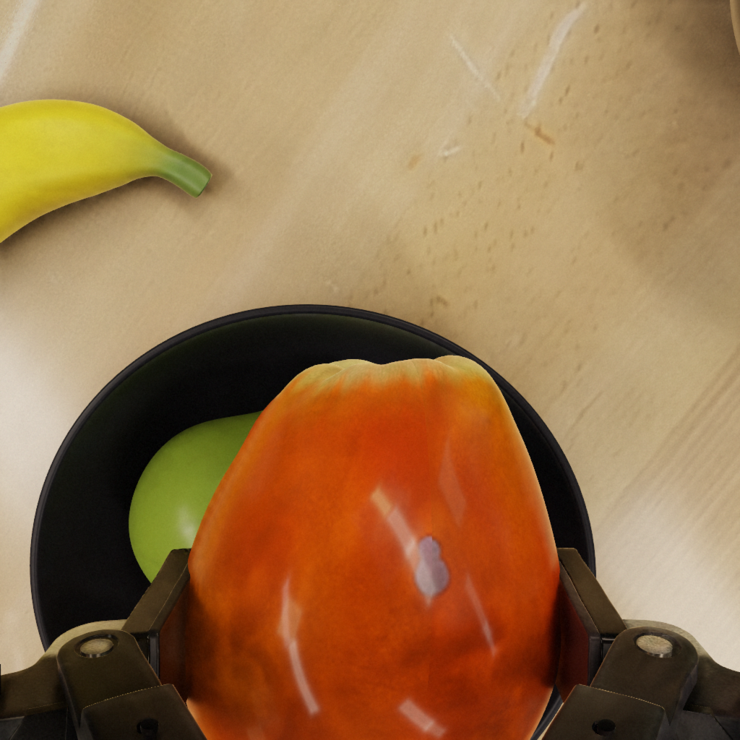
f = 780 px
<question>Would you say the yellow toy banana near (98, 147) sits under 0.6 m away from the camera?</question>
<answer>yes</answer>
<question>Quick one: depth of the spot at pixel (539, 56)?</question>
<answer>about 267 mm</answer>
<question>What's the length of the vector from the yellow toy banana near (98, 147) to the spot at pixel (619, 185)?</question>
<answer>about 176 mm</answer>
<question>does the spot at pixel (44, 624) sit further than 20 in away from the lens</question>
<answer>no</answer>
